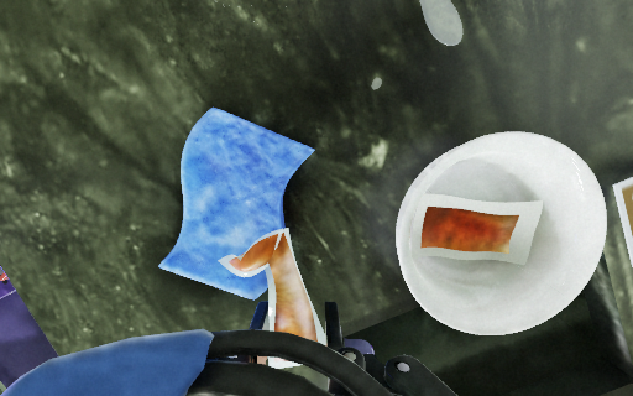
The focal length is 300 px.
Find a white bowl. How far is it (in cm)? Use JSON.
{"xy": [460, 287], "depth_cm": 20.6}
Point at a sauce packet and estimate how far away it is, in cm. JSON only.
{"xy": [435, 225], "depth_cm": 20.4}
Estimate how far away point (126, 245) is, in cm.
21.1
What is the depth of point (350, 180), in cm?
20.8
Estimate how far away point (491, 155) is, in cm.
18.6
